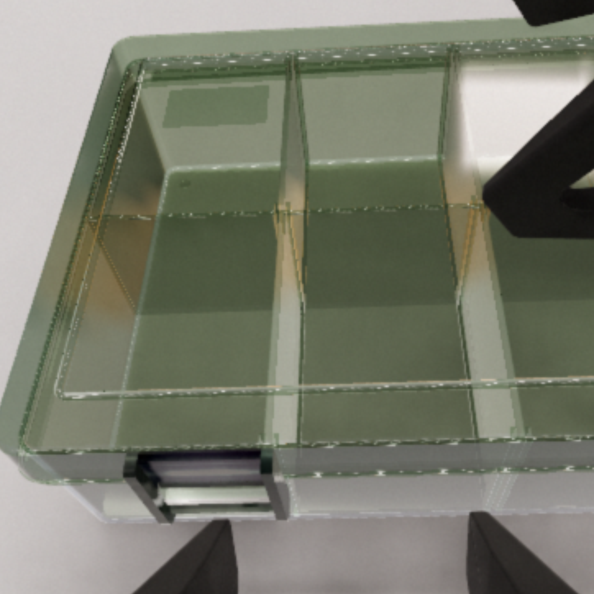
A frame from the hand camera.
Q1. What's the as-the-crow-flies distance from point column 10, row 214 to point column 461, row 563? Give it in millimeters. Return JSON.
A1. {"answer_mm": 183}

Q2. depth from camera for point column 217, row 476
Give it in millimeters. Return JSON.
A2. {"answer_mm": 119}

Q3. How much extra distance from the camera does point column 46, row 494 have compared with point column 461, row 563? Give it in millimeters. Return JSON.
A3. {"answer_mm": 22}

Q4. Does the gap between the lens and point column 10, row 214 exceed 100 mm? Return JSON.
A4. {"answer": true}

Q5. Is the camera closer to point column 219, row 10 than to point column 69, row 153? Return JSON.
A5. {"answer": false}

